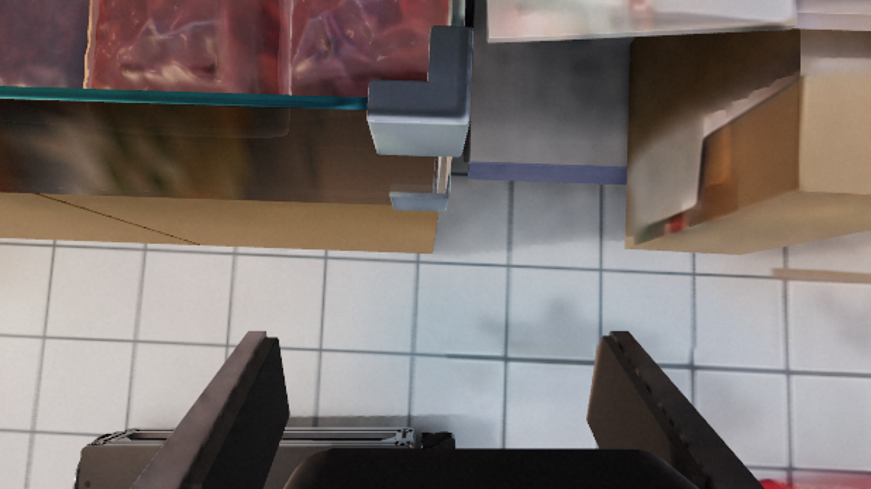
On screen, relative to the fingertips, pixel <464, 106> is higher.
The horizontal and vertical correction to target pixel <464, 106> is 1 centimeter to the right and 5 centimeters up.
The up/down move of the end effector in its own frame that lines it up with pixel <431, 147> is 3 centimeters up.
